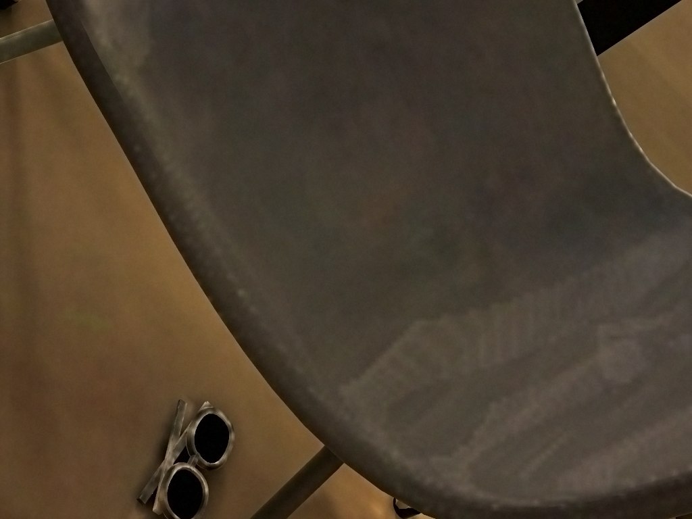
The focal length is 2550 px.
**the camera and the spot at pixel (670, 146) more than 3.7 feet apart?**
yes

**Is the sunglasses at pixel (188, 490) further back in the scene than the spot at pixel (399, 353)?**
yes

**does the spot at pixel (476, 99) exceed 8.8 feet in distance from the camera**
no

**Distance of the spot at pixel (459, 66) from the lens? Round it.**
5 feet.

**Camera distance of the spot at pixel (369, 492)? Round it.**
The depth is 7 feet.

**Could you tell me how far apart the spot at pixel (299, 341) and the sunglasses at pixel (188, 490) really are? Round it.**
Somewhere around 2 feet.

**Next, the distance between the spot at pixel (399, 353) and the spot at pixel (369, 492). Round it.**
I'd say 2 feet.

**How far does the camera sit from the spot at pixel (299, 341)? Round it.**
I'd estimate 5 feet.

